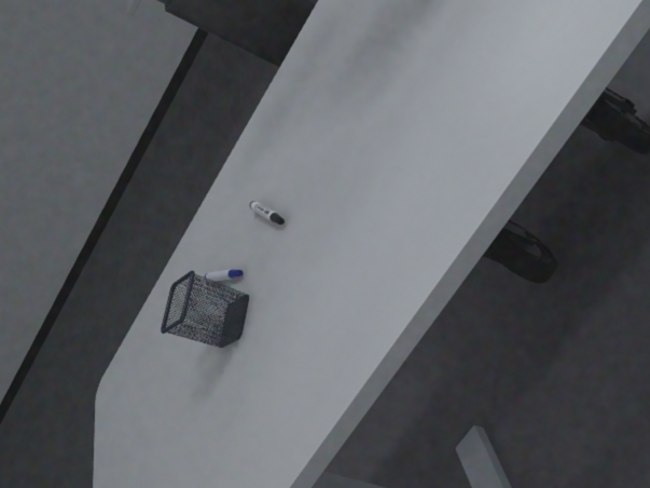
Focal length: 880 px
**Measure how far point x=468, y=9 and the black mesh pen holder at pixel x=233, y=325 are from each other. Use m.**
Approximately 0.54 m

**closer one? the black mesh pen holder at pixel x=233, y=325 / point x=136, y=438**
The black mesh pen holder at pixel x=233, y=325

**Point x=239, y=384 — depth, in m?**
Approximately 1.20 m

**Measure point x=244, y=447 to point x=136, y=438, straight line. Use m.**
Approximately 0.44 m

